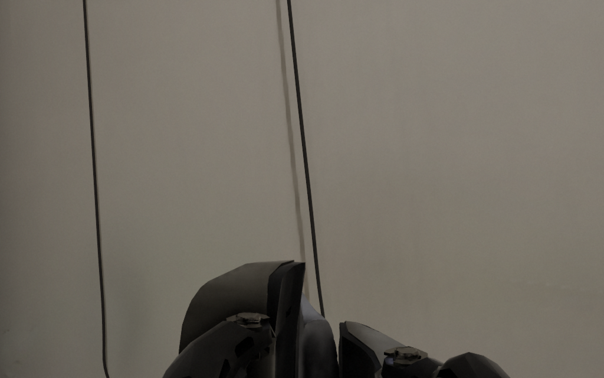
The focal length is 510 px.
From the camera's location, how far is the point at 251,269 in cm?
11.9

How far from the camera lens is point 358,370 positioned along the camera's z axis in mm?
124

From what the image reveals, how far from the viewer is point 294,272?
0.123 meters

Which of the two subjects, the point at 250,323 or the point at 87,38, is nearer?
the point at 250,323

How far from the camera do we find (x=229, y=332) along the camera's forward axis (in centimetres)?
9.0

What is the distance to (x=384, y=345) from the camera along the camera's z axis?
0.405 ft

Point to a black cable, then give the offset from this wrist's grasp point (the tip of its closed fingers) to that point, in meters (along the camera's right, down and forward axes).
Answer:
(289, 15), offset (-0.017, -0.204, 0.312)

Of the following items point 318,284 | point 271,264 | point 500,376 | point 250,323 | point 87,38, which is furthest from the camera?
point 87,38

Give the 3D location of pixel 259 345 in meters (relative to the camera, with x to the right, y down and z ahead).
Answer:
(-0.008, 0.029, 0.094)

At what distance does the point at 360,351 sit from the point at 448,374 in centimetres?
4.0

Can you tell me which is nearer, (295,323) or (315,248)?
(295,323)

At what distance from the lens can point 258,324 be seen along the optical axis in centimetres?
9.7

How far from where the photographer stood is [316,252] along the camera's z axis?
17.55 inches

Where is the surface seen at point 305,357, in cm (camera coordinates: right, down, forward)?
(0.1, 4.7, 14.2)

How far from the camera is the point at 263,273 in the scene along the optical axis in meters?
0.116

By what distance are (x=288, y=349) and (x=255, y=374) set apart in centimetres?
3.3
